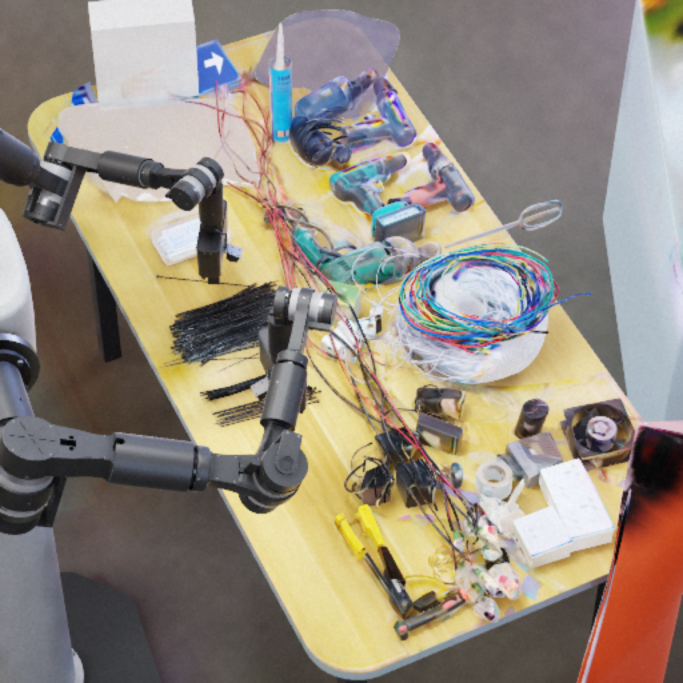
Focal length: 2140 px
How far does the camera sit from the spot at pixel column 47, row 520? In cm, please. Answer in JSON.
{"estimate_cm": 342}
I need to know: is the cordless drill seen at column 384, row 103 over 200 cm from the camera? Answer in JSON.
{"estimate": true}
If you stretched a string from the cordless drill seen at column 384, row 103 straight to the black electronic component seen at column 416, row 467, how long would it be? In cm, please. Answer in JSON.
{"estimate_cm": 100}
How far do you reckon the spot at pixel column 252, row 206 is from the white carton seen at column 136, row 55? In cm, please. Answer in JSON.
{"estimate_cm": 42}
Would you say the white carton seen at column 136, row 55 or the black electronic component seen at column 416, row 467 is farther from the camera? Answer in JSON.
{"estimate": "white carton"}
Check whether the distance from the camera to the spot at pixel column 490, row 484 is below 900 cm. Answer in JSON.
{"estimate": true}
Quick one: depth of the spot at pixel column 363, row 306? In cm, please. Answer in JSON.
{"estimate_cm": 428}
